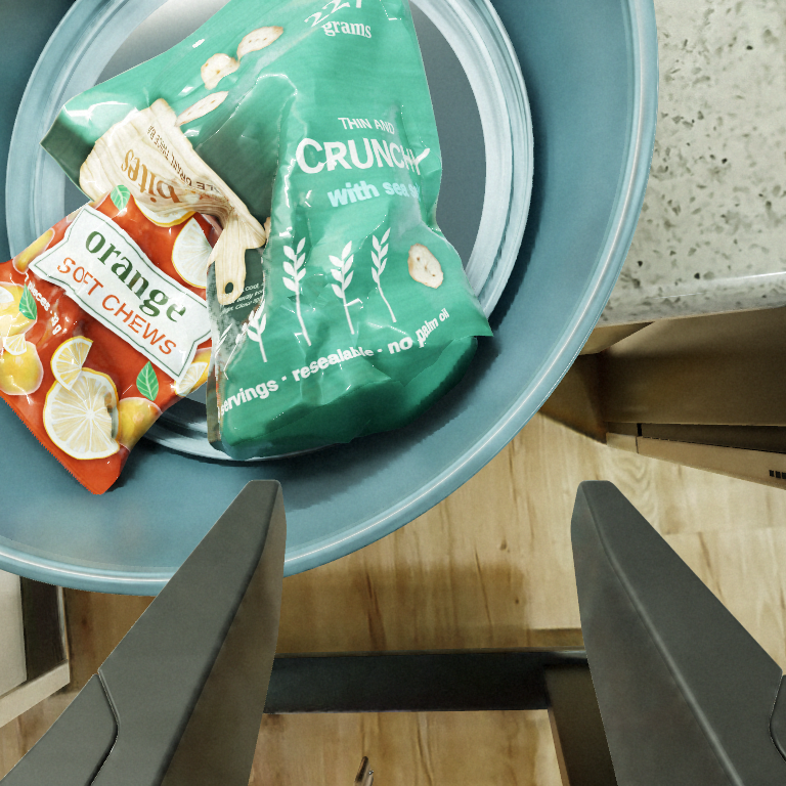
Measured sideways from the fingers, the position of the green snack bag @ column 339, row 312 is two centimetres left.
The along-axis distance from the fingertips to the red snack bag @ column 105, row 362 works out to sixteen centimetres.
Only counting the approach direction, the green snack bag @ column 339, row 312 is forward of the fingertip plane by thirteen centimetres.
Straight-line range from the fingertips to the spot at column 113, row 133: twenty-five centimetres.
